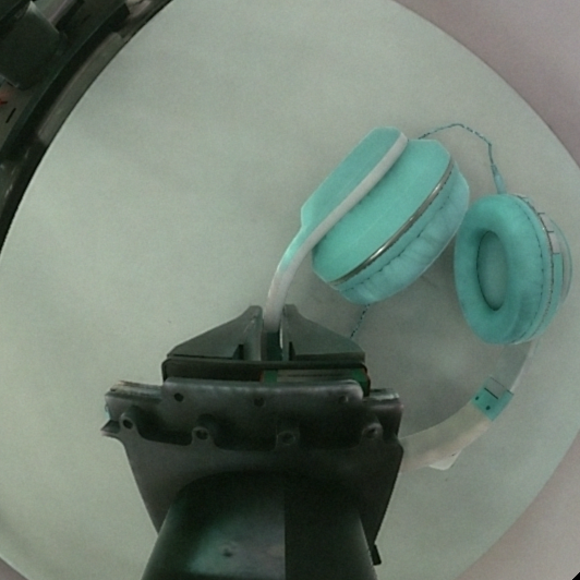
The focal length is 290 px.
Less than 100 millimetres between the lens and point <524, 439>?
Answer:
No
Less than 90 millimetres between the lens and point <361, 467>?
Answer:
Yes
Less than 400 millimetres between the lens and point <479, 455>?
Answer:
Yes
